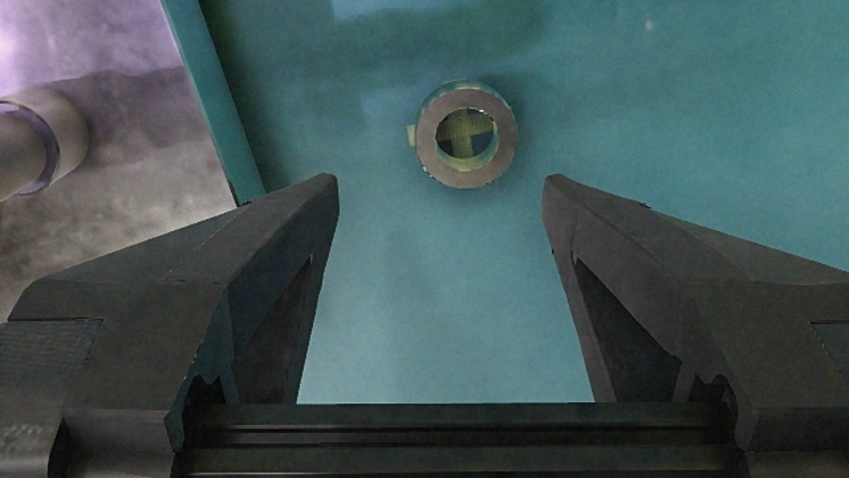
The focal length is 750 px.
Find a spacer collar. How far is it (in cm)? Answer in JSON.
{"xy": [455, 175], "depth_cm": 18.3}
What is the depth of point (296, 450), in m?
0.09
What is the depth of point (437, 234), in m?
0.20
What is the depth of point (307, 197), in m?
0.14
